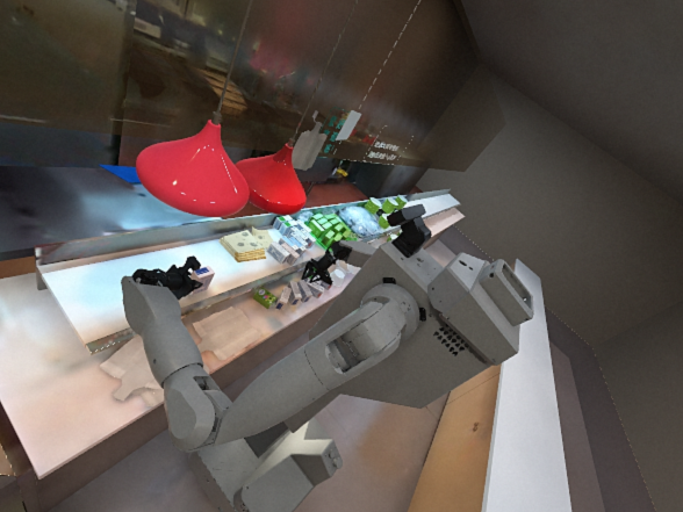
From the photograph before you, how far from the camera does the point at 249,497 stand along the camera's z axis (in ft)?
3.829

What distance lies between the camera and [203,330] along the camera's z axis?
3.678 ft

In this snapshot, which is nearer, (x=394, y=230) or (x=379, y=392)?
(x=379, y=392)

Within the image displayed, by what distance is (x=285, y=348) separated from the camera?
217.3 centimetres

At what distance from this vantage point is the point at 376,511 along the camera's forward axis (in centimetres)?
169.6

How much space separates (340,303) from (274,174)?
51.3 cm

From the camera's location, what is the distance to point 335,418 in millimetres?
1980

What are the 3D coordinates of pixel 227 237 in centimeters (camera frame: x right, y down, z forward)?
(-53.1, -8.5, 133.9)

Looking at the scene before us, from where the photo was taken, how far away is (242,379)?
6.074ft

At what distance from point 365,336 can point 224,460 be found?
1.209 metres

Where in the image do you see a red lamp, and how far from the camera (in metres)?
[177, 165], 0.731 metres

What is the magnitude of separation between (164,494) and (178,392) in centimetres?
115.1

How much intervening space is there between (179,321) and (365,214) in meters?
1.739

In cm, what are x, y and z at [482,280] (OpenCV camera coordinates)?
(32.0, 5.6, 63.0)

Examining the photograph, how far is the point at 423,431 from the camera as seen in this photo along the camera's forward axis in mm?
2285

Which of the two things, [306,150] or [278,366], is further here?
[306,150]

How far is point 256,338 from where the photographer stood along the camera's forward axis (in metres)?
1.221

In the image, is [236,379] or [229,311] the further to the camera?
[236,379]
